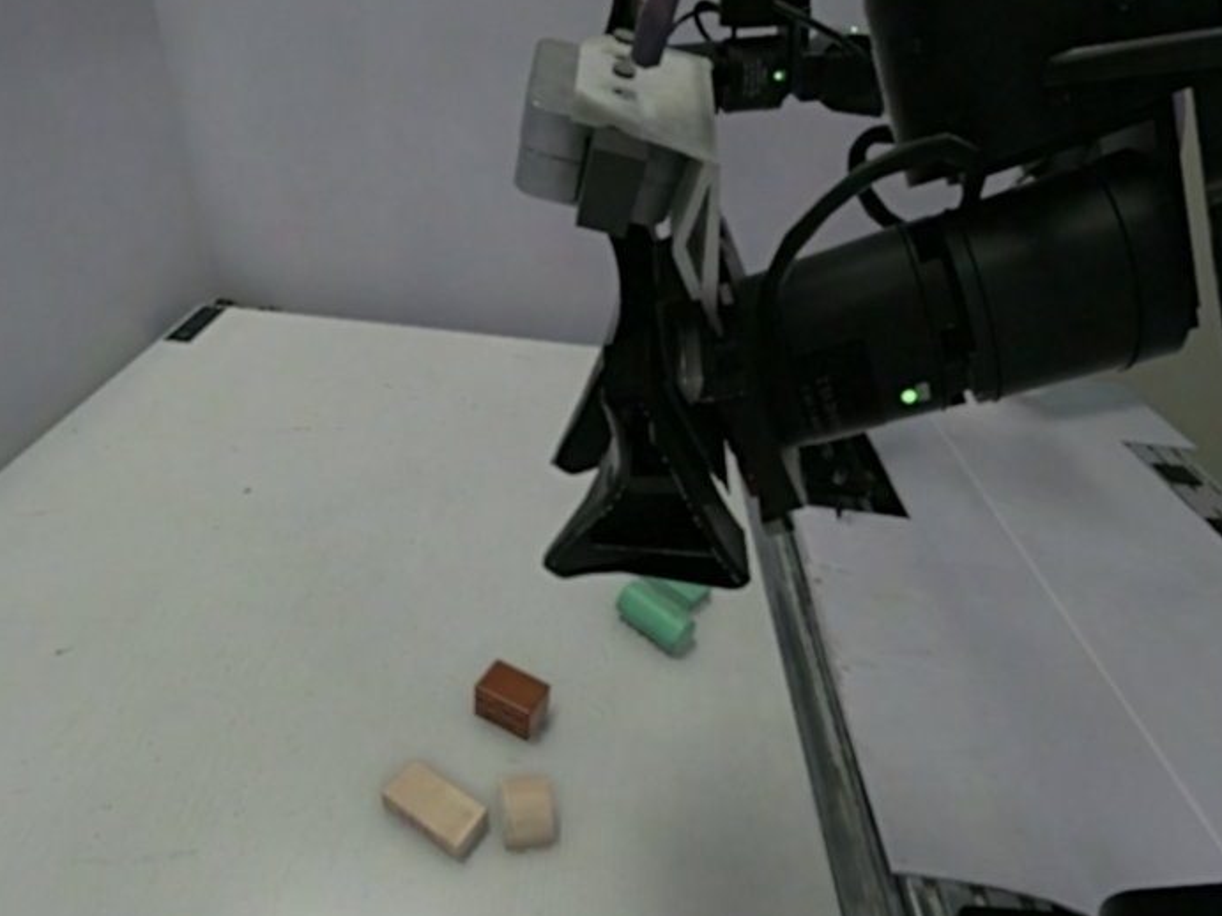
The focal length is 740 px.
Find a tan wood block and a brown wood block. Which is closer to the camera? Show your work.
Tan wood block: at (405, 796), depth: about 45.3 cm
Brown wood block: at (497, 702), depth: about 50.2 cm
Depths: 45.3 < 50.2
Closer to the camera: tan wood block
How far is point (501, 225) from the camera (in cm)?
100.4
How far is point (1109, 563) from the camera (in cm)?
74.2
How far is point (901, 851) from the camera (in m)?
0.471
